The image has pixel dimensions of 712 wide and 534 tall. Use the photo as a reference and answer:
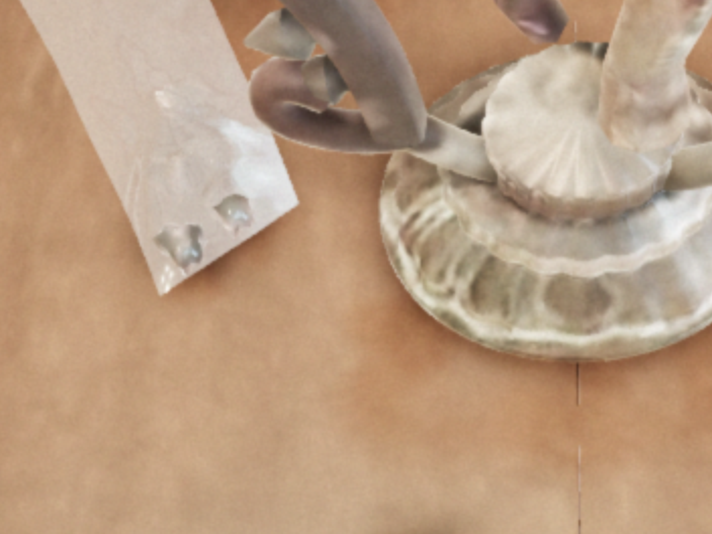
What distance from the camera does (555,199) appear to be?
0.230 metres

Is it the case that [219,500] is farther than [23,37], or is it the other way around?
[23,37]

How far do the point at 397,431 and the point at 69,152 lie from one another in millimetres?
101

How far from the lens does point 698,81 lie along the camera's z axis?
0.894 ft

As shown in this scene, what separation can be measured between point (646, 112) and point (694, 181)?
0.042 meters

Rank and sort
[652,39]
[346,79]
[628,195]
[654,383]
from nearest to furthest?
1. [652,39]
2. [346,79]
3. [628,195]
4. [654,383]

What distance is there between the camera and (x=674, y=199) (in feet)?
0.783

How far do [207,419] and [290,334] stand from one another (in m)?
0.024

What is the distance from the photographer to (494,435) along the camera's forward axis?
0.253m

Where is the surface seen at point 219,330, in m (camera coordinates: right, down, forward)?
(-0.029, 0.013, 0.270)

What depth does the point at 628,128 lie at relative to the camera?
198 millimetres

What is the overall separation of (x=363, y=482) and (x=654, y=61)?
111mm

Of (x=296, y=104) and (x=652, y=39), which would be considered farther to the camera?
(x=296, y=104)

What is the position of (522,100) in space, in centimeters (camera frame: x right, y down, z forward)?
(3.1, -3.1, 23.5)

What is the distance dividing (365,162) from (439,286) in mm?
39

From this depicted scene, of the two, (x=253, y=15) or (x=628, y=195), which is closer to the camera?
(x=628, y=195)

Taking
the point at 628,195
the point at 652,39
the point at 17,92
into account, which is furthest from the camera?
the point at 17,92

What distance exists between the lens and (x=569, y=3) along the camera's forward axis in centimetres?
29.0

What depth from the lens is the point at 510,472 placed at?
0.819 ft

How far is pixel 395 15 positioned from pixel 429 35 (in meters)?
0.010

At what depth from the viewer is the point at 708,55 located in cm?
28.0

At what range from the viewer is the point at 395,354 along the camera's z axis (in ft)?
0.861

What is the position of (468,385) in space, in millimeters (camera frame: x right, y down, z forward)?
(23, 24, 258)
